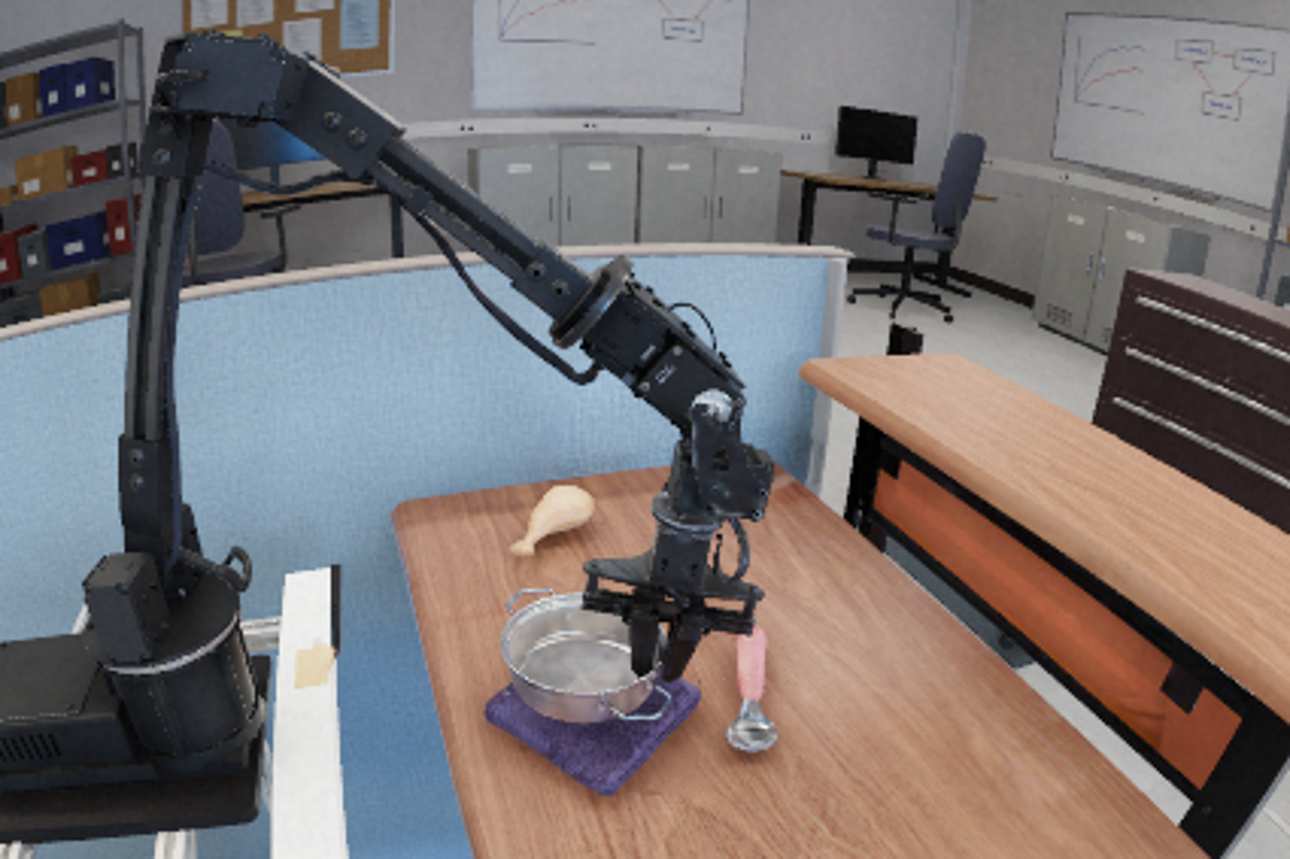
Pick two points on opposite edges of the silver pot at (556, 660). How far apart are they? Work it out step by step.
Physical span ≈ 9.7 cm
Opposite edges: (500, 655), (663, 655)
Span in pixels = 663 − 500 = 163 px
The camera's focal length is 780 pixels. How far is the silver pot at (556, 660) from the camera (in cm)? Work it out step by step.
Distance from the camera = focal length × physical span / span in pixels = 780 × 9.7 / 163 = 46.4 cm
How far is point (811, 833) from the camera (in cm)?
40.7
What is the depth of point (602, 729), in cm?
44.9
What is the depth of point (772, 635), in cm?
56.3
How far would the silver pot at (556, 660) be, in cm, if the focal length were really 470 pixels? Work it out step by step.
Distance from the camera = focal length × physical span / span in pixels = 470 × 9.7 / 163 = 28.0 cm
